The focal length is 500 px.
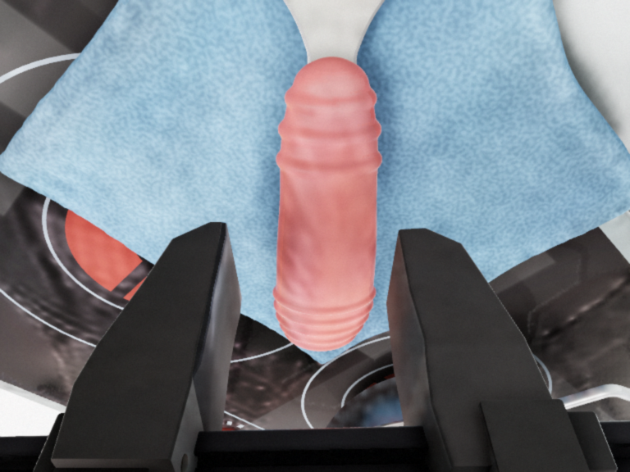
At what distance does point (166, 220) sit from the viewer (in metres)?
0.115

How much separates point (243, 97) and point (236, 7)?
0.053 feet

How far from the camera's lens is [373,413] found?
14.4cm

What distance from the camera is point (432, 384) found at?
6.8 cm

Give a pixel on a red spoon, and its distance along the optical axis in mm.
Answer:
(326, 211), 94 mm

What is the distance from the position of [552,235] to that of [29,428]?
214 millimetres

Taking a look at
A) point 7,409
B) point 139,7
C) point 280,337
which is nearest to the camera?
point 139,7

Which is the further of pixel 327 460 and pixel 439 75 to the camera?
pixel 439 75

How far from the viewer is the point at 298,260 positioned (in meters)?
0.102

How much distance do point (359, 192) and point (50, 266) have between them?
9.5 centimetres

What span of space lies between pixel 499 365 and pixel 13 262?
0.423 feet

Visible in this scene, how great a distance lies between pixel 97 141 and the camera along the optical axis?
101mm

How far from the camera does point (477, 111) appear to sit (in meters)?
0.096

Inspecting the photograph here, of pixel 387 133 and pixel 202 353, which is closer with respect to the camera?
pixel 202 353

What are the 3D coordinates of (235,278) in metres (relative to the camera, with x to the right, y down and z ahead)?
(-0.016, 0.008, 0.098)

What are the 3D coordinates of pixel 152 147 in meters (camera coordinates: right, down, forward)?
(-0.034, -0.018, 0.103)

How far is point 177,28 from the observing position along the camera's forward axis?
8.6 centimetres

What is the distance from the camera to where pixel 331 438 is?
0.069 meters
